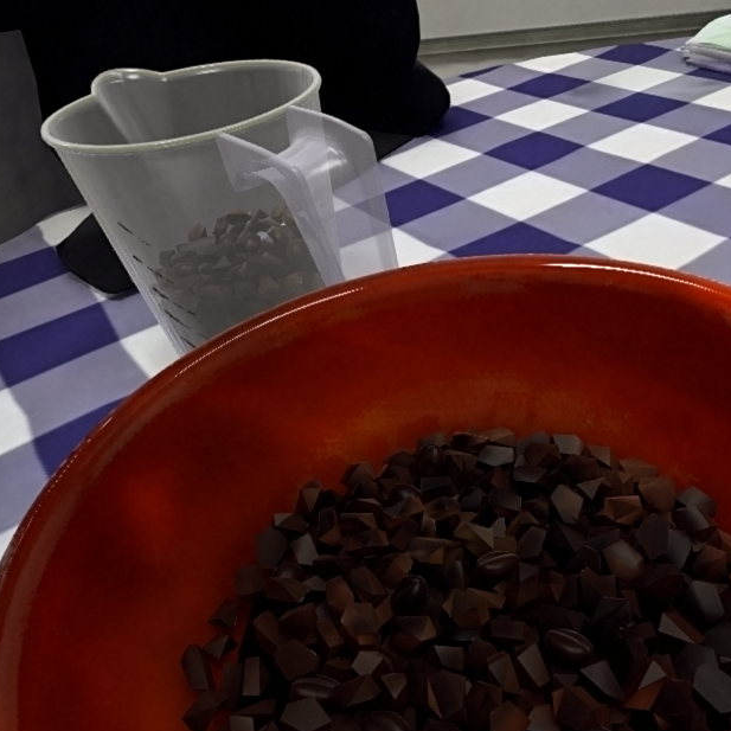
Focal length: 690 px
Prompt: Does the spot at (x=707, y=707) appear deeper in the image than the spot at (x=286, y=690)?
[1] No
[2] Yes
Response: [1]

Prompt: Does the spot at (x=463, y=252) appear deeper in the image than the dark brown chunks at pixel (x=508, y=713)?
[1] Yes
[2] No
Response: [1]

Prompt: Does the spot at (x=486, y=720) appear deeper in the image than the spot at (x=402, y=338)?
[1] No
[2] Yes
Response: [1]

Prompt: What's the distance to the spot at (x=524, y=524) from the camera position?
[1] 22.1 cm
[2] 14.9 cm
[3] 6.7 cm
[4] 10.0 cm
Response: [2]

Prompt: Quick one: depth of the spot at (x=231, y=479)?
[1] 3.9 cm
[2] 6.4 cm
[3] 10.4 cm
[4] 16.8 cm
Response: [4]

Prompt: So how far is the spot at (x=524, y=524) from the dark brown chunks at pixel (x=508, y=713)?
[1] 2.2 cm
[2] 4.6 cm
Response: [2]

Prompt: What is the direct line distance between the spot at (x=463, y=252) and the spot at (x=231, y=479)?
[1] 17.4 cm
[2] 52.8 cm
[3] 10.0 cm
[4] 30.3 cm
Response: [1]

